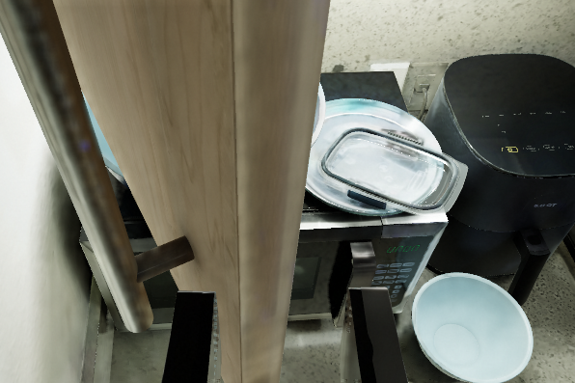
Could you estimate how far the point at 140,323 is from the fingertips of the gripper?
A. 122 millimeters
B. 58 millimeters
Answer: A.
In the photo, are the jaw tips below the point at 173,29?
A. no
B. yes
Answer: B.
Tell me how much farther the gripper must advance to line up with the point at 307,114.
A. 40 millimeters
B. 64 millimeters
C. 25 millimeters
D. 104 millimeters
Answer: C.
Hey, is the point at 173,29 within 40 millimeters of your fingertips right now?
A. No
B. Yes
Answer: A.
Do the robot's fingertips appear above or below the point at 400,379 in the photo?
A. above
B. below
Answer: A.
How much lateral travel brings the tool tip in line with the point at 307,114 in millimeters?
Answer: 5 millimeters to the right
